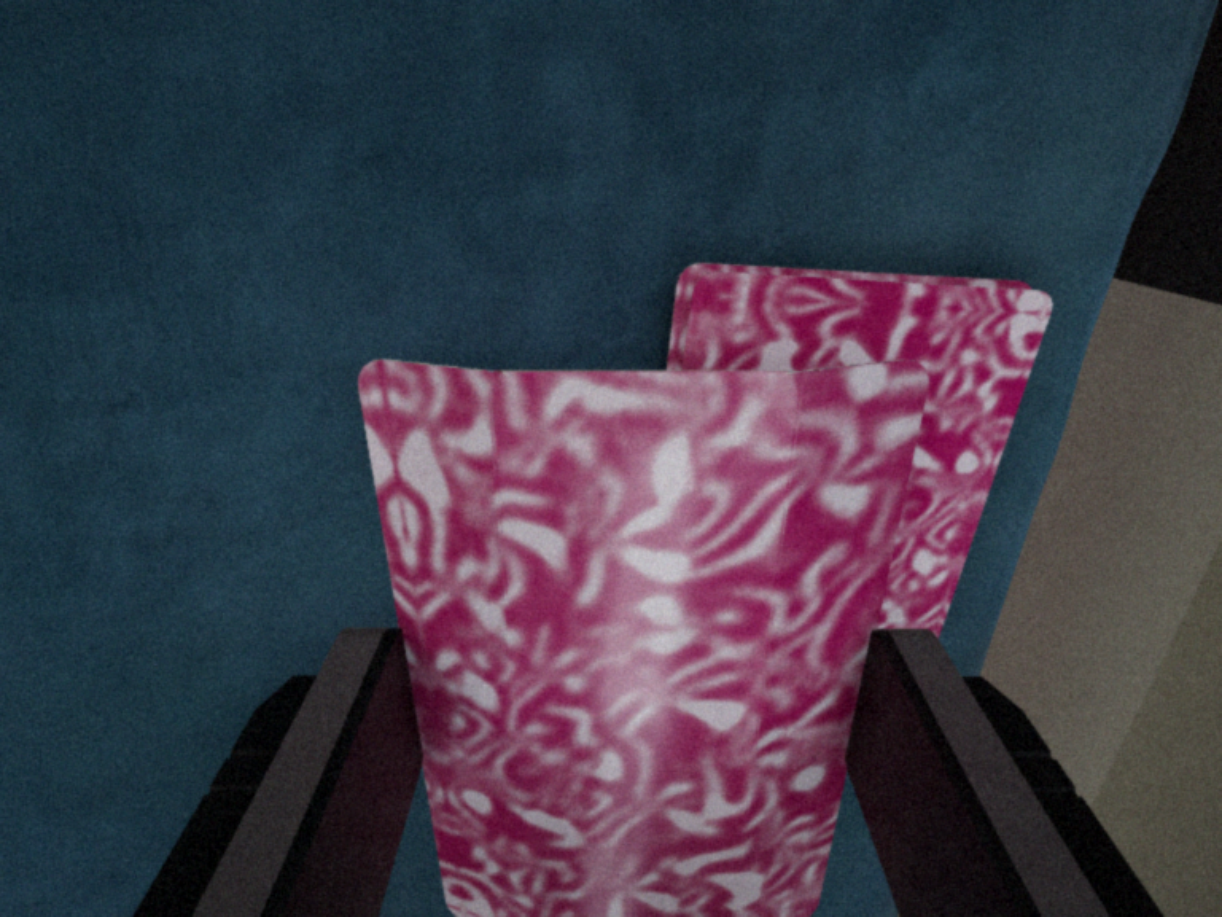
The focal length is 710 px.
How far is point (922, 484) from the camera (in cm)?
11.9
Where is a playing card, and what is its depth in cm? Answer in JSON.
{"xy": [718, 631], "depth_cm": 7.6}
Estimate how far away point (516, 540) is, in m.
0.071
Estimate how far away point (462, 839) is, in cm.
9.6
